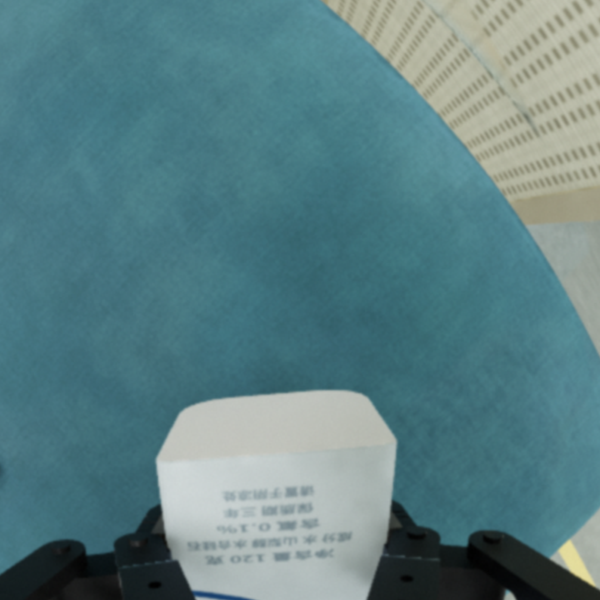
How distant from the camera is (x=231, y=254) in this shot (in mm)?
223

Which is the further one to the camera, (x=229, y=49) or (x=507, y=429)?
(x=507, y=429)

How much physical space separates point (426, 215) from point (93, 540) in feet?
0.818

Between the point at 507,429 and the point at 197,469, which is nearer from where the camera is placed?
the point at 197,469

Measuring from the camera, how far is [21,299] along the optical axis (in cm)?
21.6

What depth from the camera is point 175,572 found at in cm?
7.6

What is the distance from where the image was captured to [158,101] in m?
0.213

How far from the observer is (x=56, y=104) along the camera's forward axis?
0.684 ft

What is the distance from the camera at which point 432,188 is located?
22.6 cm

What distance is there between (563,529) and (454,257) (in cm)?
18.8

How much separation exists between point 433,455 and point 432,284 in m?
0.090

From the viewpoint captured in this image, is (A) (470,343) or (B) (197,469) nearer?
(B) (197,469)

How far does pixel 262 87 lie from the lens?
0.216 metres

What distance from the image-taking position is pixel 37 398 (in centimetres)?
22.2

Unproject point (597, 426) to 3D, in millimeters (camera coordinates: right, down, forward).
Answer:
(181, 65, 247)

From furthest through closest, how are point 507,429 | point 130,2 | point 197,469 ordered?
1. point 507,429
2. point 130,2
3. point 197,469

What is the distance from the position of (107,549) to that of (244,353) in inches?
5.54

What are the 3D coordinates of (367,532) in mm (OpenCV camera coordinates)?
(17, 56, 107)

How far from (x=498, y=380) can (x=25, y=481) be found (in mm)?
265

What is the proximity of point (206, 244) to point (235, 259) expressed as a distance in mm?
15

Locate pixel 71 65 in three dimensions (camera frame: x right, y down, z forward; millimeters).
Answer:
(-108, -123, 207)

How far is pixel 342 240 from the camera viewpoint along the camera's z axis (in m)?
0.226

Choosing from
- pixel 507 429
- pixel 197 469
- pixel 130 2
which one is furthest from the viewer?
pixel 507 429
